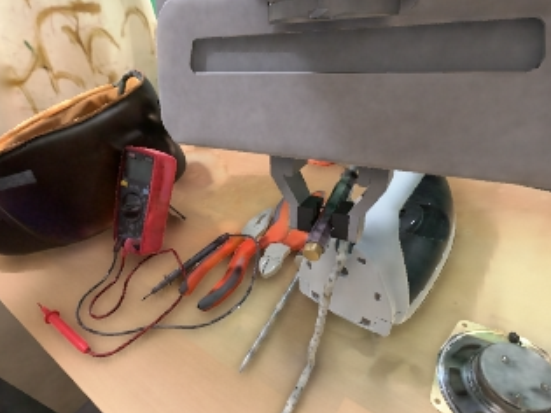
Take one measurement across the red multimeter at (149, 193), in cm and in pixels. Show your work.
Actual size ≈ 12.8 cm
Opposite edges: (149, 149), (149, 253)
Apparent size = 253 - 149 = 104 px
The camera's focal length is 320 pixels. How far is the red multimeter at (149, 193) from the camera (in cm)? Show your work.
Depth = focal length * actual size / apparent size = 320 * 12.8 / 104 = 39.4 cm
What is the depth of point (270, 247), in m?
0.378
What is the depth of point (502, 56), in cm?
10.8
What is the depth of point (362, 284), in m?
0.246
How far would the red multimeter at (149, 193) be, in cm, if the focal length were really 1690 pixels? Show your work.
Depth = focal length * actual size / apparent size = 1690 * 12.8 / 104 = 208.0 cm
